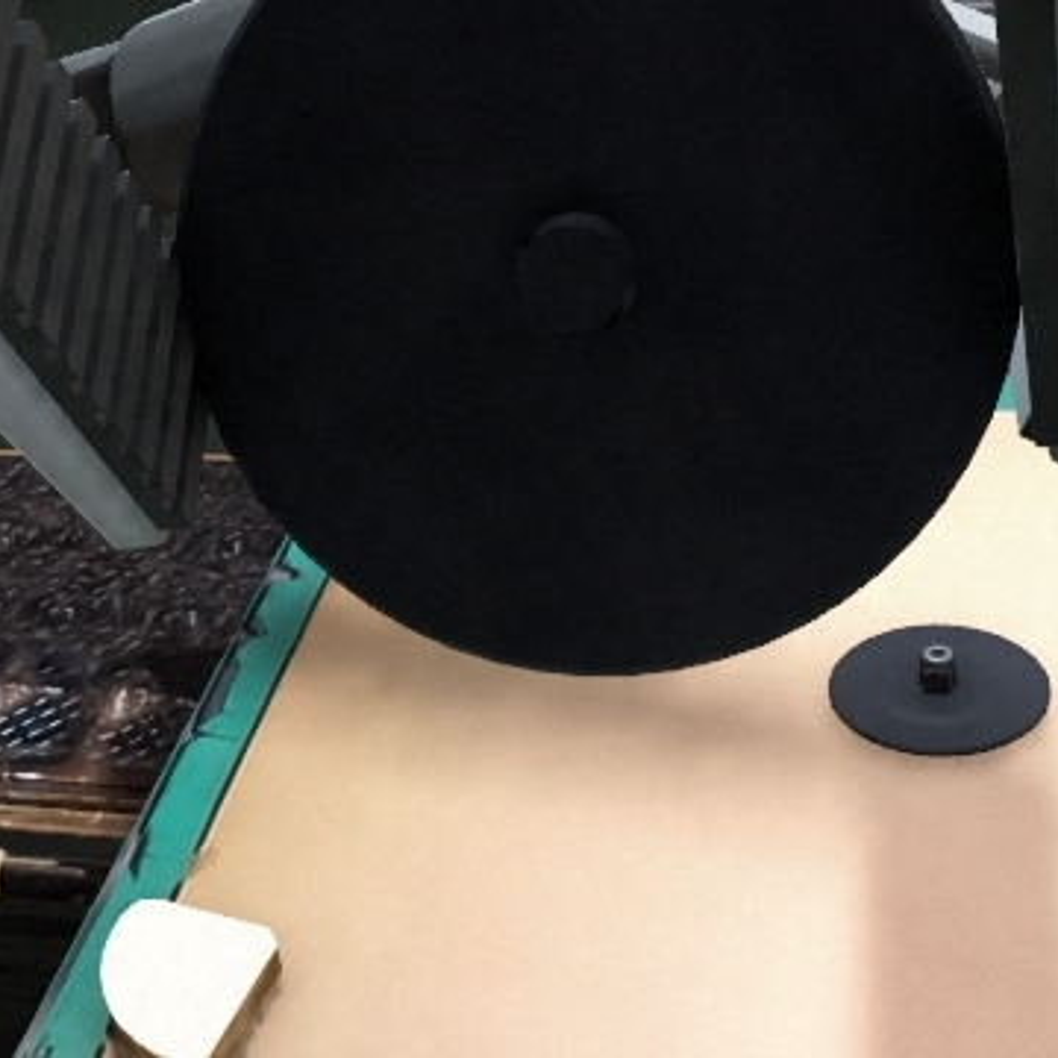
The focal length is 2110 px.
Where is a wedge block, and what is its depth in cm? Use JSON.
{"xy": [192, 962], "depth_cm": 55.7}
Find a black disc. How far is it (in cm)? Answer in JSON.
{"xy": [994, 695], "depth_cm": 61.7}
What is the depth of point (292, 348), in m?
0.165
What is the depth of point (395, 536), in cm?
16.7
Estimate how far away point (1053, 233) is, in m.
0.125
